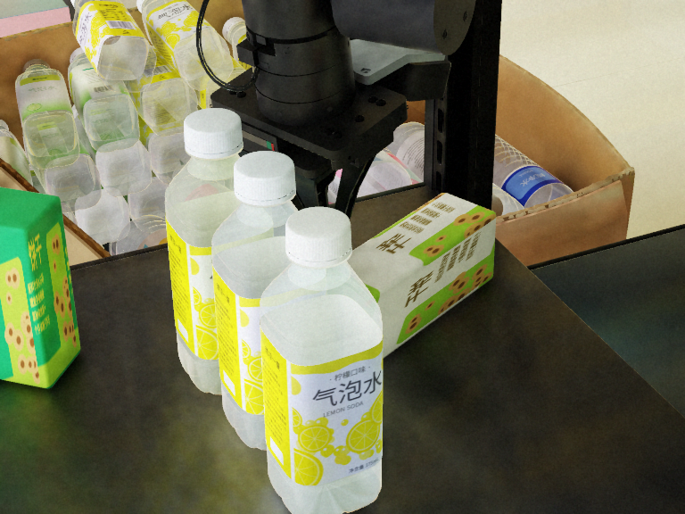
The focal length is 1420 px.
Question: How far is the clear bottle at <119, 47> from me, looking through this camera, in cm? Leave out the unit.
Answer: 146.4

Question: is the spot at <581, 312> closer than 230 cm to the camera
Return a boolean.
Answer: true

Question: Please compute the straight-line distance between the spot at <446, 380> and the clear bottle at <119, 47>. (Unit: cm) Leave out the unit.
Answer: 73.9

